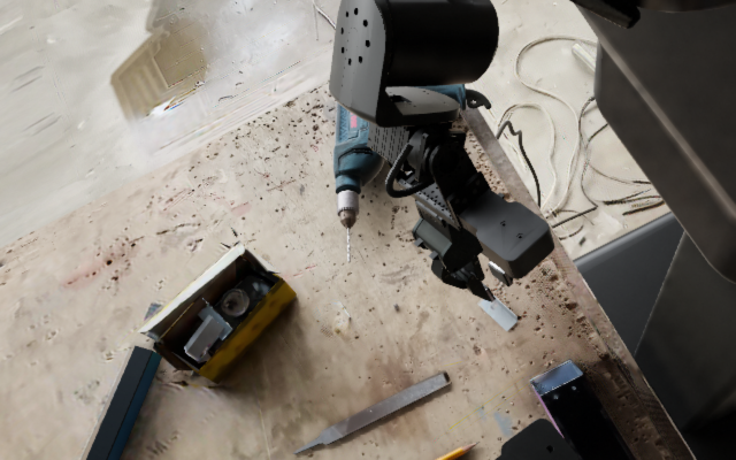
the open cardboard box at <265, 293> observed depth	33.7 inches
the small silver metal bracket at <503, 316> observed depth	32.2 inches
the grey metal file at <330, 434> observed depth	31.6 inches
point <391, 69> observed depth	21.8 inches
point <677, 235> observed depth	53.6 inches
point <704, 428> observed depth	47.9 inches
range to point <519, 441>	22.5 inches
